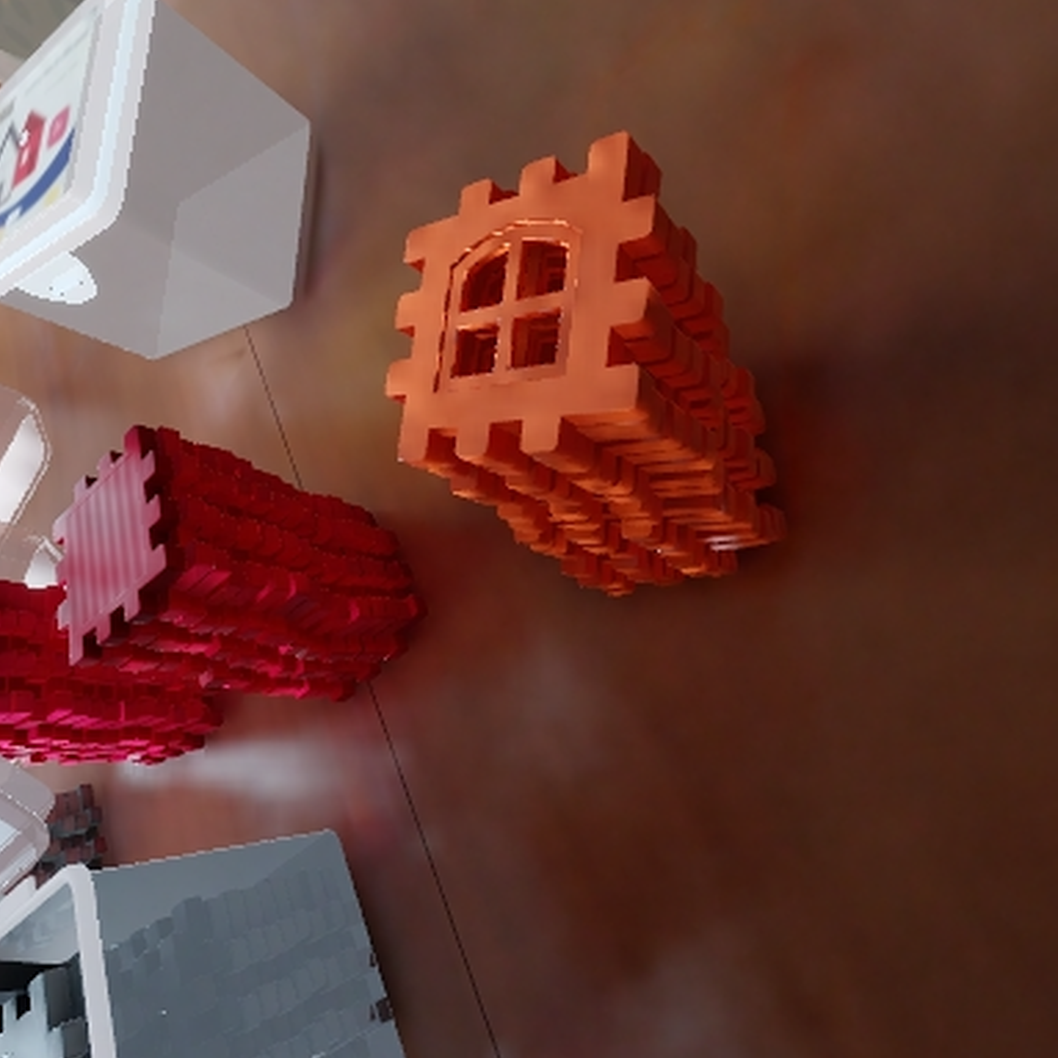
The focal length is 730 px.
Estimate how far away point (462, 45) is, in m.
0.284
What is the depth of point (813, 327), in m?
0.182
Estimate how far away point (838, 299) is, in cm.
18.0
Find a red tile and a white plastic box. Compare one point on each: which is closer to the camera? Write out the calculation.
Red tile: pixel (189, 520), depth ≈ 18.8 cm
White plastic box: pixel (142, 111), depth ≈ 26.5 cm
Comparison: 18.8 < 26.5
Answer: red tile
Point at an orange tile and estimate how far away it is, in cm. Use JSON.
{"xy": [595, 357], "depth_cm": 11.5}
